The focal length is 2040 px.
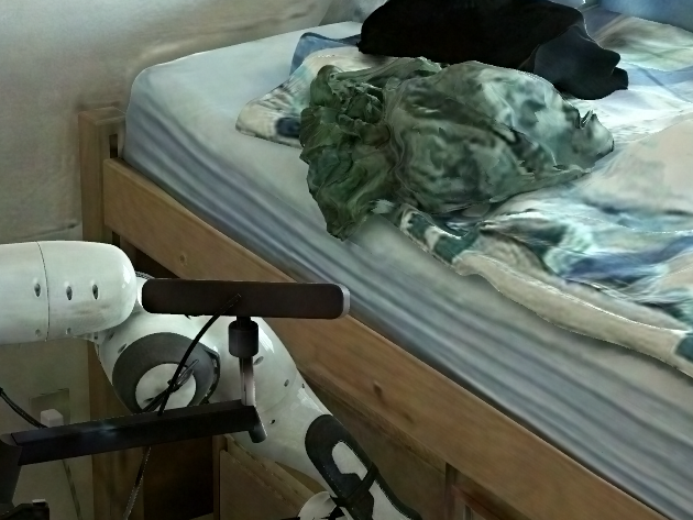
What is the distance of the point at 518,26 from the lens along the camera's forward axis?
114.63 inches

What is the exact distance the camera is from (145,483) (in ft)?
11.23

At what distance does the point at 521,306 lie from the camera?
7.668 ft

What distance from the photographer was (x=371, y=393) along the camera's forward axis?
8.545 feet

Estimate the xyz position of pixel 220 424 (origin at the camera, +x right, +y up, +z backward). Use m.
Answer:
(-0.108, -0.142, -1.751)

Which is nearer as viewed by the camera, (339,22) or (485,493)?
(485,493)

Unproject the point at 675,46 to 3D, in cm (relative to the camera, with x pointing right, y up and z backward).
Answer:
(50.6, 32.8, -312.2)

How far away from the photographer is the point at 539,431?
2305 millimetres

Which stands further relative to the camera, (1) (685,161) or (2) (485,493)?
(2) (485,493)

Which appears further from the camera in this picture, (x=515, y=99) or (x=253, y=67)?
(x=253, y=67)

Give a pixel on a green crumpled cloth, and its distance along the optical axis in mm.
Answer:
[534,144], 2497 mm

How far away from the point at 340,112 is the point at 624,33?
72.4 cm

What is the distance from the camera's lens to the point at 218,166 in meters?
2.85

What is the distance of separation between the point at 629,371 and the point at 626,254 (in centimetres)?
23.0

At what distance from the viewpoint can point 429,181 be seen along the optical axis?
8.142 feet

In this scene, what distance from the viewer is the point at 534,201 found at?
249.2 centimetres

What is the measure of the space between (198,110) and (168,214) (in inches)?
6.66

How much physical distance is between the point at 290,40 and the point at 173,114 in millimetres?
303
